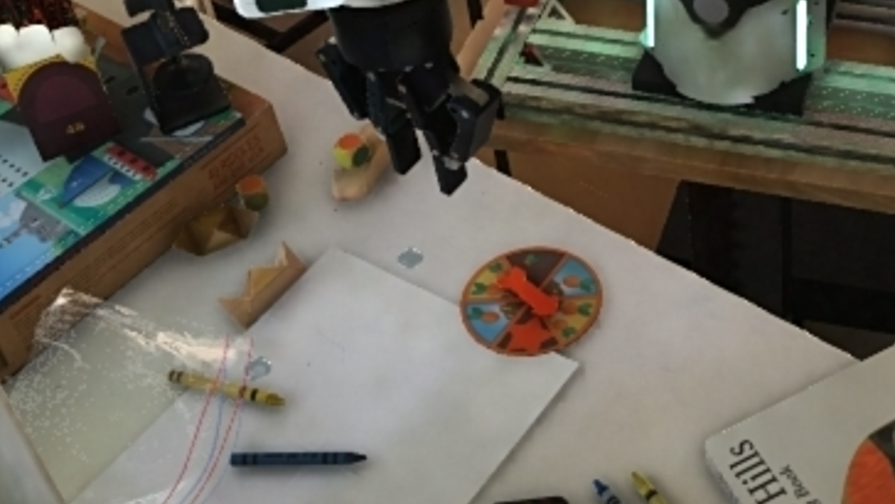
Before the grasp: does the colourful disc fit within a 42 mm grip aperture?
No.
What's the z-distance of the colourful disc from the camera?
1052 mm.
